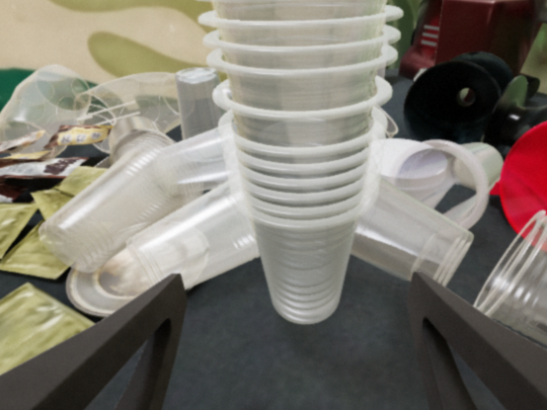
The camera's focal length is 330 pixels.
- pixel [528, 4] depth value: 40 cm.
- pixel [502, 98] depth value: 27 cm.
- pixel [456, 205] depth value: 27 cm.
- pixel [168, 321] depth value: 10 cm.
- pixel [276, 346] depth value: 17 cm.
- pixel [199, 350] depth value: 17 cm.
